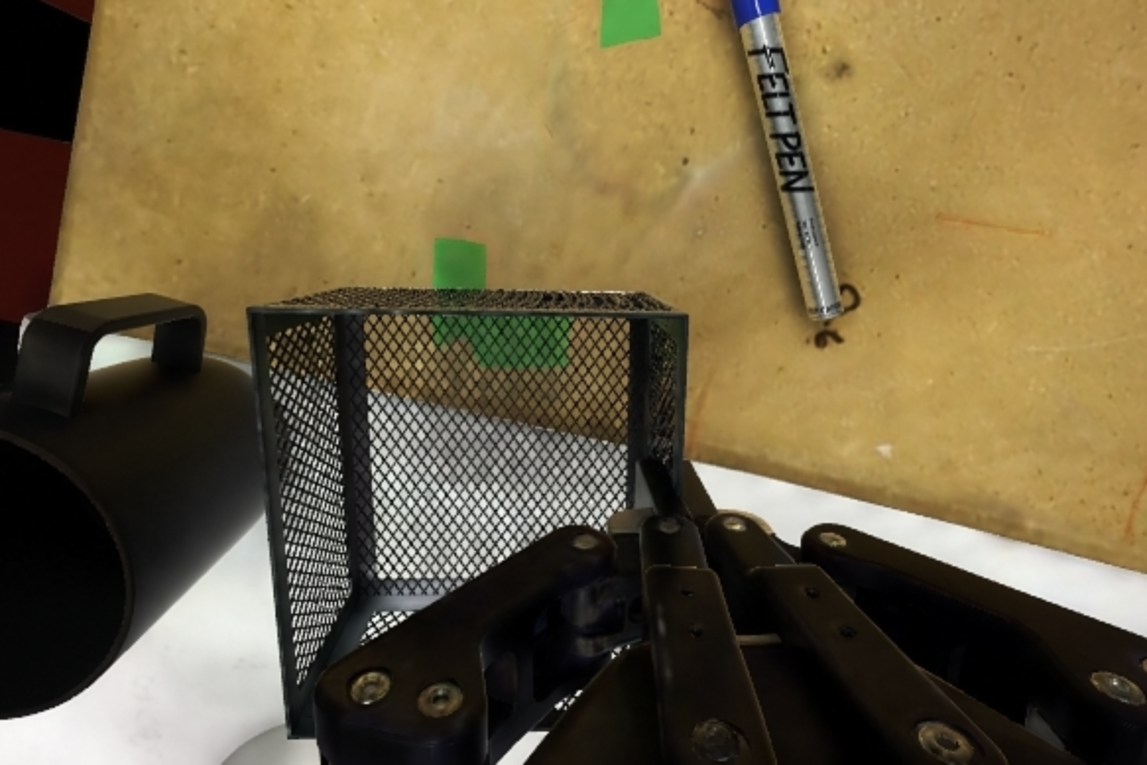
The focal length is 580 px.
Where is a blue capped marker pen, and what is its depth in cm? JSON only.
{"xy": [787, 160], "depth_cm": 22.6}
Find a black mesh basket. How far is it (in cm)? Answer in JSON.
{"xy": [355, 439], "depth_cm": 19.5}
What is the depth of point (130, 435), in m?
0.164
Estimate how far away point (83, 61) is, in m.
0.360
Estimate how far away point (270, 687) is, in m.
0.273
